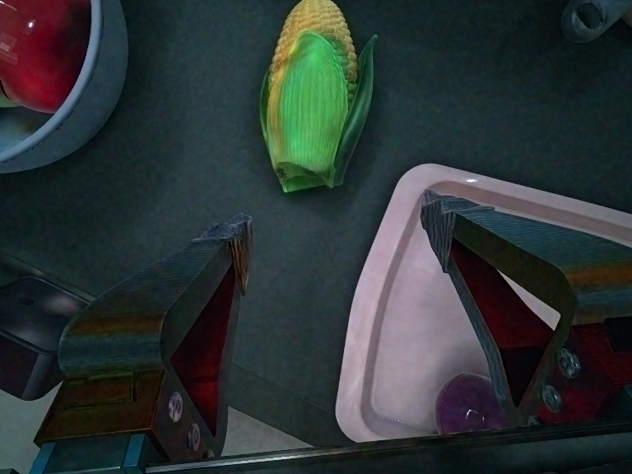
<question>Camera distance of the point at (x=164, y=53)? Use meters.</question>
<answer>0.20 m</answer>
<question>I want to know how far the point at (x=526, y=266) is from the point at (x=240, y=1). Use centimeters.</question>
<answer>19 cm</answer>
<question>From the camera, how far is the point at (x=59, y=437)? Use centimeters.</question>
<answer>7 cm</answer>
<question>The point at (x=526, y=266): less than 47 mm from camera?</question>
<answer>Nope</answer>
